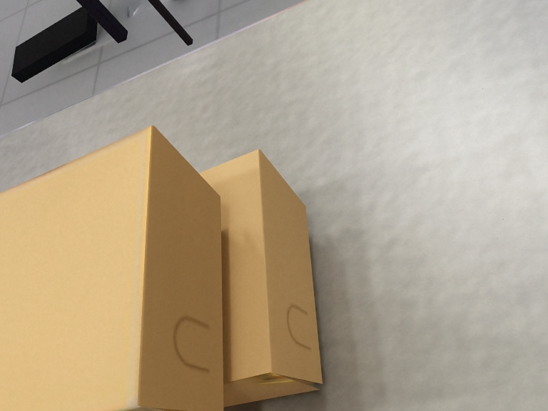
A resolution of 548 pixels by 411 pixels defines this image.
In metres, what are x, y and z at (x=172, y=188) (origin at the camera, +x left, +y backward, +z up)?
(0.033, -0.220, 0.006)

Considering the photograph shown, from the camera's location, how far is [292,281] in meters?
0.260

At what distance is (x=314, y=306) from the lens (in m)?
0.273

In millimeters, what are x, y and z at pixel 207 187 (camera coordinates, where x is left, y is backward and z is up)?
(24, -243, 7)

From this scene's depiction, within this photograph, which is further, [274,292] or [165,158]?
[274,292]

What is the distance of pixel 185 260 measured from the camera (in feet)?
0.702

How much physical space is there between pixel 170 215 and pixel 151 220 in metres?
0.012

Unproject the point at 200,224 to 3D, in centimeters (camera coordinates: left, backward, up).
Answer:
(2.5, -23.0, -0.6)

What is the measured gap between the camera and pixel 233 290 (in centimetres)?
24.5

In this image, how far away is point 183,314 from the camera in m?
0.204

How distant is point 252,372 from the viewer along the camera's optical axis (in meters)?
0.226

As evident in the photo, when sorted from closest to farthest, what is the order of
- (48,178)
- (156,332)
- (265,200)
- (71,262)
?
(156,332), (71,262), (48,178), (265,200)

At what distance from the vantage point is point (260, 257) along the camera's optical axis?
245 millimetres

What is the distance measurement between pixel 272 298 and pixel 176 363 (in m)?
0.054

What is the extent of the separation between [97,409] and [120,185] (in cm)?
7.0

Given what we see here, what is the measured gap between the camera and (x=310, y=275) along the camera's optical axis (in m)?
0.279

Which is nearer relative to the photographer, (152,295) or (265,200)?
(152,295)

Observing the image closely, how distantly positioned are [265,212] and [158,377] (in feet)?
0.290

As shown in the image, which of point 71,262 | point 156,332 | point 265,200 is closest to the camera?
point 156,332

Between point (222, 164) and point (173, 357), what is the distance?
102 millimetres

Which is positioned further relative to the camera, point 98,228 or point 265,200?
point 265,200

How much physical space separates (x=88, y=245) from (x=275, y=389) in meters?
0.089

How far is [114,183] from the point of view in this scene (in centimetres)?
21.7
